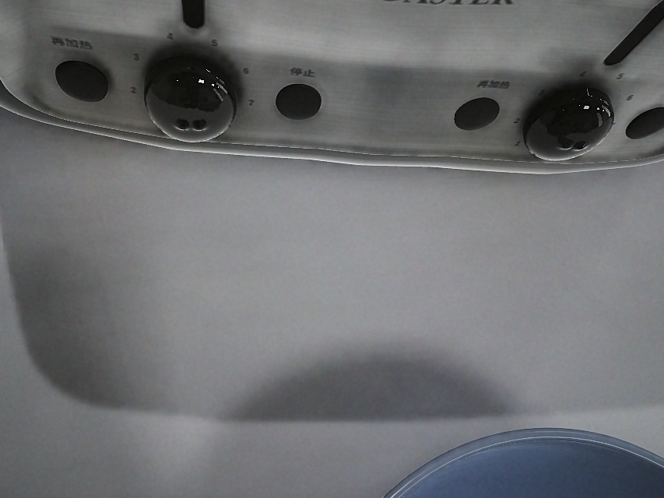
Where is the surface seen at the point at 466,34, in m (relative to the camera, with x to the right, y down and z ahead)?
(0.034, -0.054, 0.149)

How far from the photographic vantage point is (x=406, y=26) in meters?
0.143

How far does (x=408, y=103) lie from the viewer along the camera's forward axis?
0.560ft

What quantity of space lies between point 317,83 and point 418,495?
0.120 metres

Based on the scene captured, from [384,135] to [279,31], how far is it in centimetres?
5.2

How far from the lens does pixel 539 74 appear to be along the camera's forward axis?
0.167 metres

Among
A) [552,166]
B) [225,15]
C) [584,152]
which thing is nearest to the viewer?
[225,15]

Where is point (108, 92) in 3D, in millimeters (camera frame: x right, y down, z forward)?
(-62, -43, 162)

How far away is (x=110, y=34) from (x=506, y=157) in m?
0.127

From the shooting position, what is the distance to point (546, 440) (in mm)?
147

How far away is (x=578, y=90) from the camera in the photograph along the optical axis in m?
0.173

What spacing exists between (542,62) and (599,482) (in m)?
0.119

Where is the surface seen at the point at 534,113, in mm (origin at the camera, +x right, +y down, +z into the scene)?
(60, -40, 179)

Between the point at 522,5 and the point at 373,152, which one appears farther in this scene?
the point at 373,152

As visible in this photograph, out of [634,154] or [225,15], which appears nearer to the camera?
[225,15]

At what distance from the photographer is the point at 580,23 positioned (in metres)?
0.150

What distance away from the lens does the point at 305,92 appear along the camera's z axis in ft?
0.538

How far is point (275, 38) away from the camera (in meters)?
0.146

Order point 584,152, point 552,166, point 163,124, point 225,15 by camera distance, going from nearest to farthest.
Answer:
1. point 225,15
2. point 163,124
3. point 584,152
4. point 552,166

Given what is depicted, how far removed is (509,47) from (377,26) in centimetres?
3.8

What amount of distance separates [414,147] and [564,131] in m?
0.044

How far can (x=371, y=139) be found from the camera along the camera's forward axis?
7.24 inches
